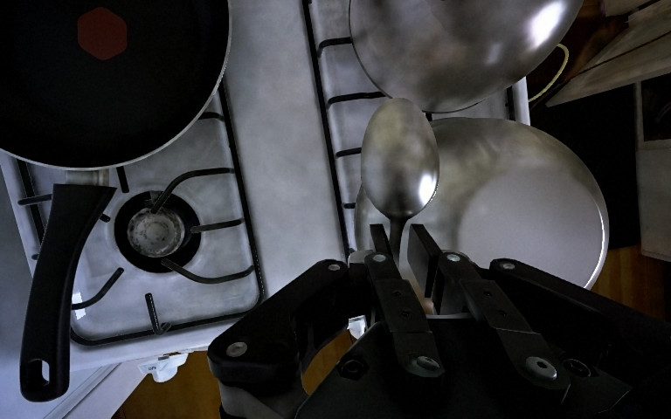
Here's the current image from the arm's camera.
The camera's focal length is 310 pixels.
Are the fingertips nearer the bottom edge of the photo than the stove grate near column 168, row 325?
No.
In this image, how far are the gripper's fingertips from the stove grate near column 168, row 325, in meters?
0.316 m.
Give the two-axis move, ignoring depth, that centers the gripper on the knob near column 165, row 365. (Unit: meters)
0.254 m left, 0.254 m down.
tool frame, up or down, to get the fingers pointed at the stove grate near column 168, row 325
Down.
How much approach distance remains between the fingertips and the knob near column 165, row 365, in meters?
0.164 m.
